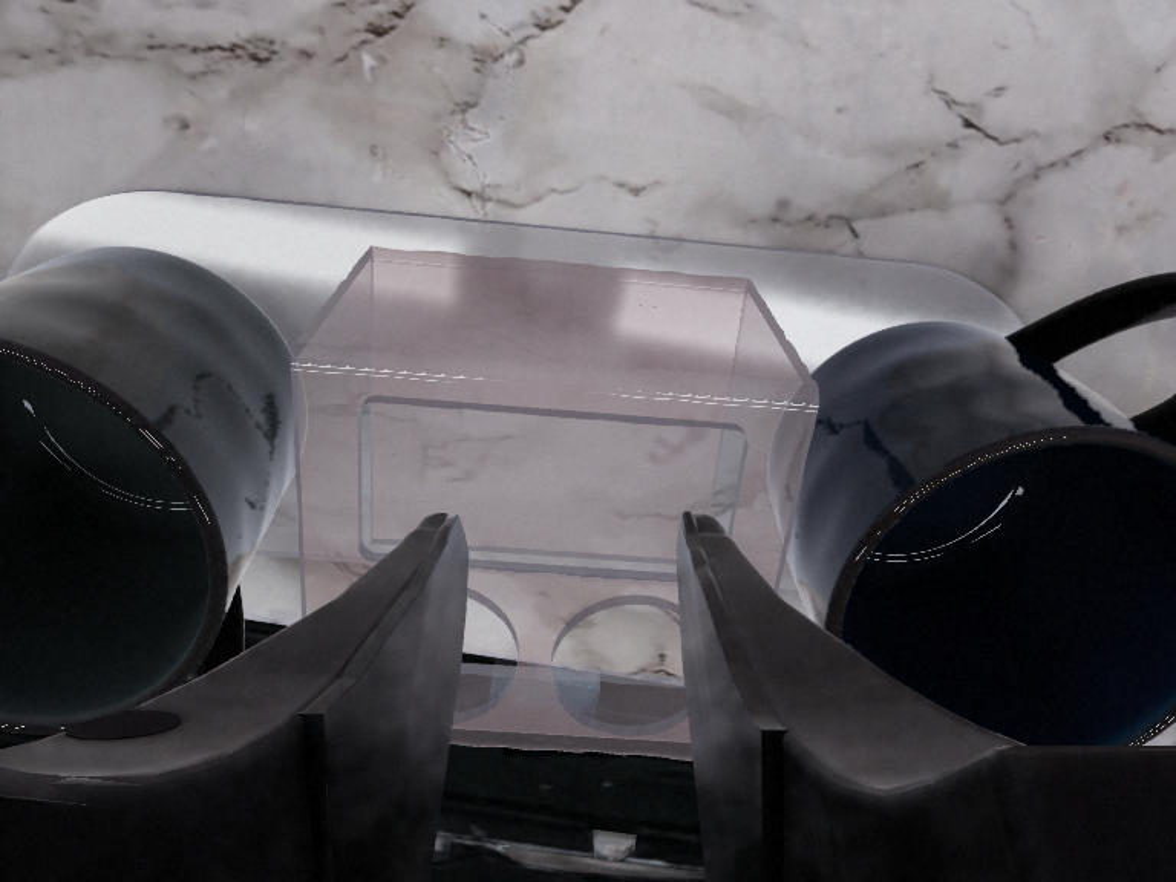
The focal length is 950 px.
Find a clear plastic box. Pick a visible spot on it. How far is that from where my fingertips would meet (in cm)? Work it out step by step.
Where the fingertips would meet: at (568, 491), depth: about 14.1 cm
Clear plastic box: at (552, 424), depth: about 26.8 cm
Ahead = object depth - fingertip depth = 26.8 - 14.1 = 12.7 cm
Right of the fingertips: about -0.7 cm
Down from the fingertips: about -1.2 cm
Straight-line distance = sqrt(ahead^2 + right^2 + down^2) = sqrt(12.7^2 + (-0.7)^2 + (-1.2)^2) = 12.8 cm
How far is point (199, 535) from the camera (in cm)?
26.8
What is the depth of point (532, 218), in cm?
25.3
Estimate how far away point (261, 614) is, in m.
0.304
